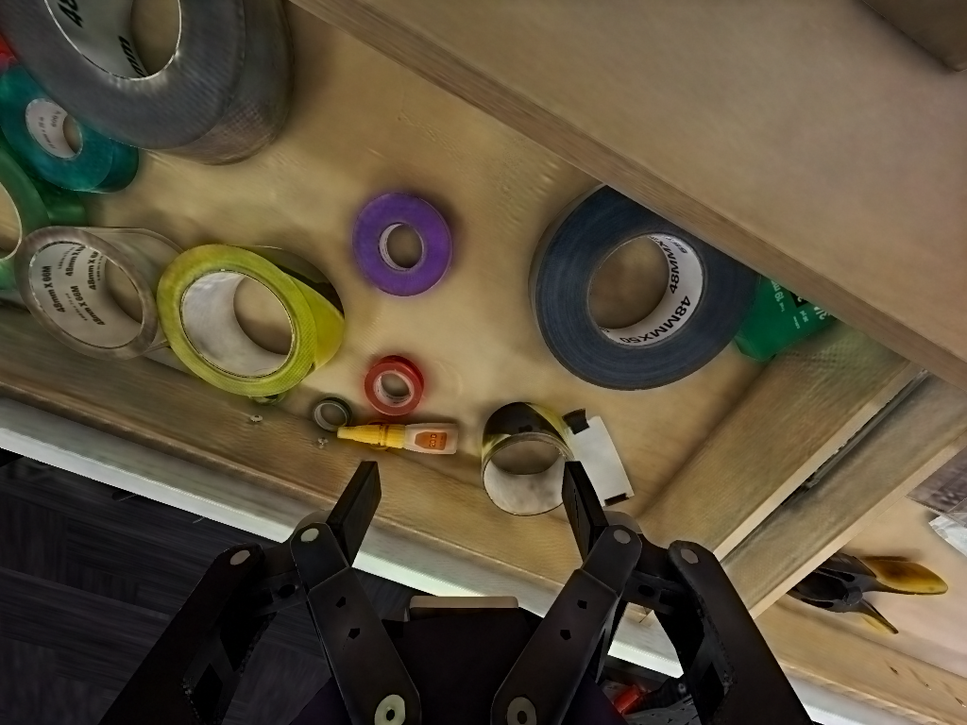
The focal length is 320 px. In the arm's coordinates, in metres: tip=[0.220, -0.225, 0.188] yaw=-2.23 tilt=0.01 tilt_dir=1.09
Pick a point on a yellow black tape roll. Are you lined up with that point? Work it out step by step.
Yellow black tape roll: pixel (510, 426)
Spot straight below the gripper: (479, 361)
Offset right in the picture ≈ 0.028 m
Offset up in the picture ≈ -0.046 m
Picture right, in the arm's axes = (cos(yaw), sin(yaw)) = (cos(-2.23), sin(-2.23)) = (-0.612, -0.790)
Picture up, in the arm's axes = (-sin(yaw), cos(yaw)) = (0.790, -0.612)
Move = offset right × picture right + offset up × picture up = 0.028 × (-0.612, -0.790) + (-0.046) × (0.790, -0.612) = (-0.053, 0.006) m
Goal = tip + move = (0.220, -0.225) + (-0.053, 0.006) = (0.167, -0.219) m
Distance to move = √((-0.053)² + 0.006²) = 0.053 m
Lined up (within 0.02 m)? 0.053 ≥ 0.02, so no
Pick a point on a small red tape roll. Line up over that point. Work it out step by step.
Small red tape roll: pixel (407, 375)
Spot straight below the gripper: (479, 361)
Offset right in the picture ≈ -0.062 m
Offset up in the picture ≈ -0.006 m
Picture right, in the arm's axes = (cos(yaw), sin(yaw)) = (cos(-2.23), sin(-2.23)) = (-0.612, -0.790)
Picture up, in the arm's axes = (-sin(yaw), cos(yaw)) = (0.790, -0.612)
Move = offset right × picture right + offset up × picture up = -0.062 × (-0.612, -0.790) + (-0.006) × (0.790, -0.612) = (0.033, 0.053) m
Goal = tip + move = (0.220, -0.225) + (0.033, 0.053) = (0.253, -0.172) m
Distance to move = √(0.033² + 0.053²) = 0.062 m
Lined up before moving (within 0.02 m)? 0.062 ≥ 0.02, so no
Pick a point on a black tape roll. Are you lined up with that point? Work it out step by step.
Black tape roll: pixel (666, 353)
Spot straight below the gripper: (479, 361)
Offset right in the picture ≈ 0.140 m
Offset up in the picture ≈ 0.025 m
Picture right, in the arm's axes = (cos(yaw), sin(yaw)) = (cos(-2.23), sin(-2.23)) = (-0.612, -0.790)
Picture up, in the arm's axes = (-sin(yaw), cos(yaw)) = (0.790, -0.612)
Move = offset right × picture right + offset up × picture up = 0.140 × (-0.612, -0.790) + 0.025 × (0.790, -0.612) = (-0.066, -0.126) m
Goal = tip + move = (0.220, -0.225) + (-0.066, -0.126) = (0.154, -0.351) m
Distance to move = √((-0.066)² + (-0.126)²) = 0.142 m
Lined up (within 0.02 m)? 0.142 ≥ 0.02, so no
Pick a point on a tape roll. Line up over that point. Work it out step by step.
Tape roll: pixel (49, 272)
Spot straight below the gripper: (479, 361)
Offset right in the picture ≈ -0.311 m
Offset up in the picture ≈ 0.080 m
Picture right, in the arm's axes = (cos(yaw), sin(yaw)) = (cos(-2.23), sin(-2.23)) = (-0.612, -0.790)
Picture up, in the arm's axes = (-sin(yaw), cos(yaw)) = (0.790, -0.612)
Move = offset right × picture right + offset up × picture up = -0.311 × (-0.612, -0.790) + 0.080 × (0.790, -0.612) = (0.254, 0.197) m
Goal = tip + move = (0.220, -0.225) + (0.254, 0.197) = (0.474, -0.028) m
Distance to move = √(0.254² + 0.197²) = 0.321 m
Lined up before moving (within 0.02 m)? 0.321 ≥ 0.02, so no
